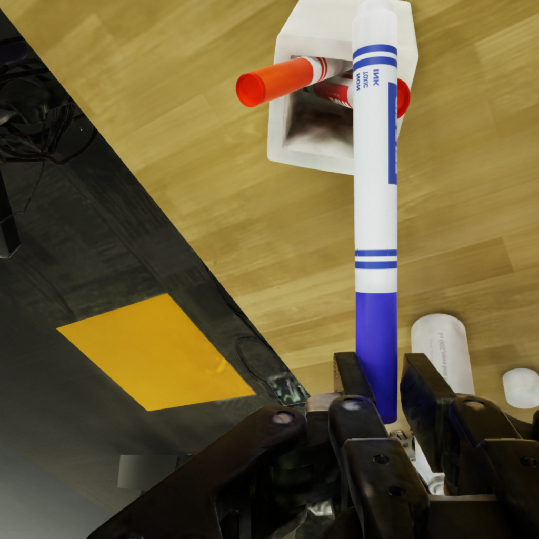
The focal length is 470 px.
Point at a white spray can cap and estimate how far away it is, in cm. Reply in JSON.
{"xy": [523, 389], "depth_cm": 45.4}
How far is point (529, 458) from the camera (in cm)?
9.1
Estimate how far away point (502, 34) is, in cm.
28.6
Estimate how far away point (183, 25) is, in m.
0.32
